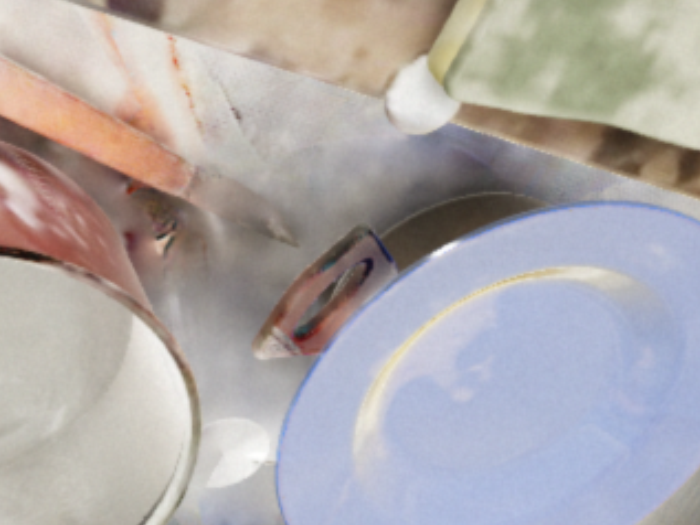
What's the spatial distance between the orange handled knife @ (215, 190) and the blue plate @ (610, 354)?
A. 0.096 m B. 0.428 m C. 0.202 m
C
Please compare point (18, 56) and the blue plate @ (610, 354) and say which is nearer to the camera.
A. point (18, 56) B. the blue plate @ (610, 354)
A
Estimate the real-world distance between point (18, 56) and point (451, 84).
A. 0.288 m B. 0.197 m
B
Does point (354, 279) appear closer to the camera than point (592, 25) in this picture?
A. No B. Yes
A
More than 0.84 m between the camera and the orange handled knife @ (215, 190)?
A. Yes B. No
B
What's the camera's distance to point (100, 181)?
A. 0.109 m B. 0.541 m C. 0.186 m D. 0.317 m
B
